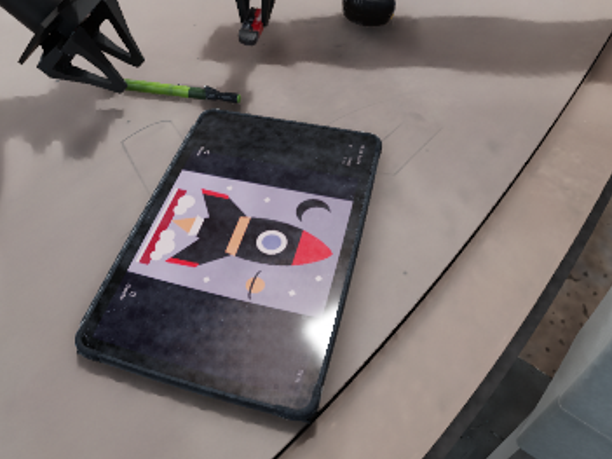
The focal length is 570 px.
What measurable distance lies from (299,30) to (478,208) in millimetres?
307

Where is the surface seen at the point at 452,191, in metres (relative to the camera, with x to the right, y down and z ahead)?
(0.122, -0.030, 0.461)

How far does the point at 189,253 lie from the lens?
404 millimetres

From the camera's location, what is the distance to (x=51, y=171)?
18.64 inches

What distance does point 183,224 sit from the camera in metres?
0.422

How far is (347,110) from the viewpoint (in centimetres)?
52.6

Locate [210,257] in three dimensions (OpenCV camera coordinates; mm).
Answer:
(-68, 20, 403)

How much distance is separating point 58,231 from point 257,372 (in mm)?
208

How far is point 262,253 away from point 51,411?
0.184 meters

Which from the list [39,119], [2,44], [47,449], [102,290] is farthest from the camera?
[2,44]

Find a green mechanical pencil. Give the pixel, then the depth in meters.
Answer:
(156, 89), 0.535 meters

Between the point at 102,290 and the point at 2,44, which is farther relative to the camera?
the point at 2,44

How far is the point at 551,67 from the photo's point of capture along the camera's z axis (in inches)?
22.68

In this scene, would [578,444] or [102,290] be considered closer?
[102,290]

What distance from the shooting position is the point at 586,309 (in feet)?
4.322

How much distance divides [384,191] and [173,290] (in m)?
0.188

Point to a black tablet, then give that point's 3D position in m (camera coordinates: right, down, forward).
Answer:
[292, 220], at (-0.010, -0.007, 0.425)

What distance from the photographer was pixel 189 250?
406mm

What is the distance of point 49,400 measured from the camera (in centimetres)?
34.0
